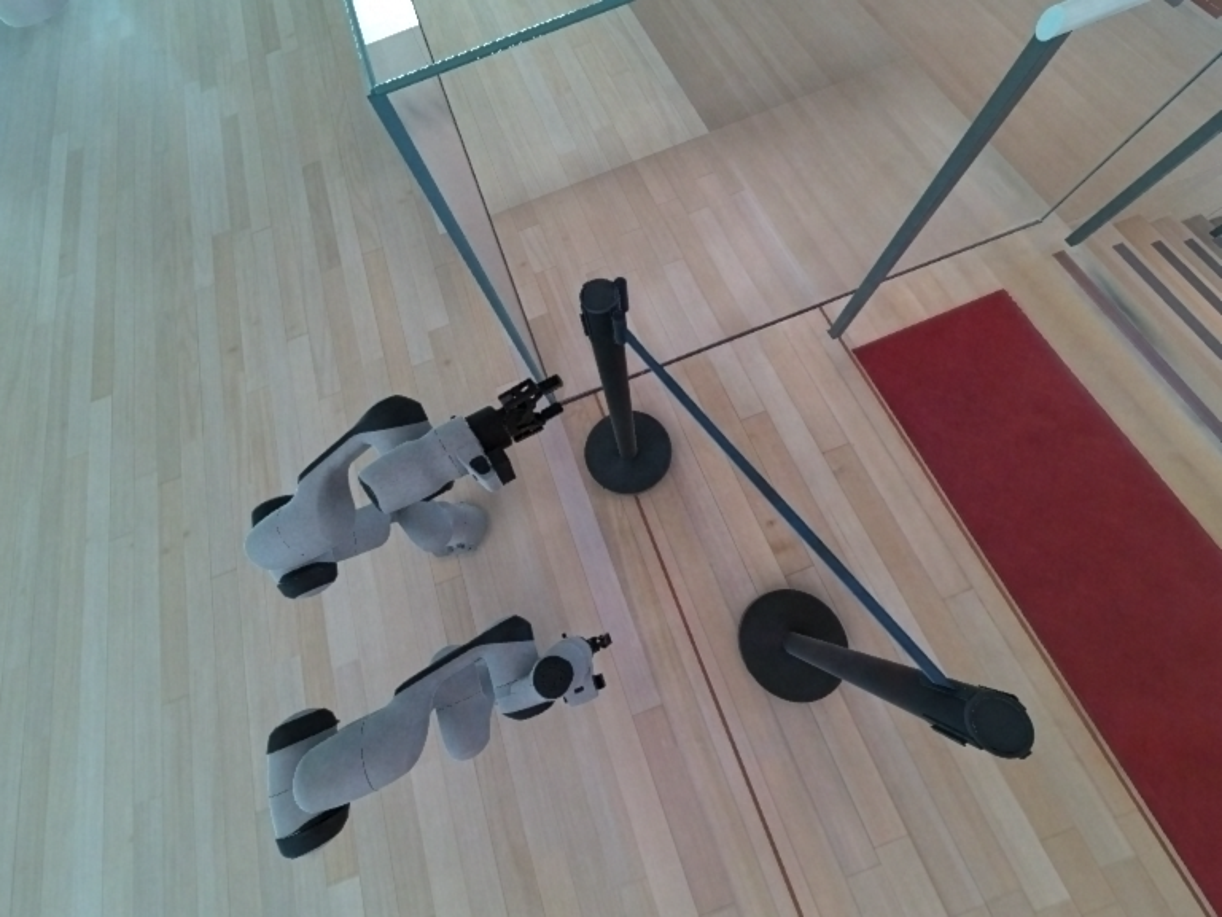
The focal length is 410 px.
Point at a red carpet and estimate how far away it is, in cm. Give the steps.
Pixel: (1025, 503)
Edges: (1035, 633), (1200, 526)
Size in the image = sqrt((1200 - 1035)^2 + (633 - 526)^2) = 197 px
Physical size: about 62.2 cm
Depth = focal length * physical size / size in the image = 410 * 62.2 / 197 = 129.5 cm
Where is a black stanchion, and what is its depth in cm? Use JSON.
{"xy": [796, 631], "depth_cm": 124.1}
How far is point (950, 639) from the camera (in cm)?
123.5
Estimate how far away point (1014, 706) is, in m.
0.439
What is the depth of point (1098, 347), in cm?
143.6
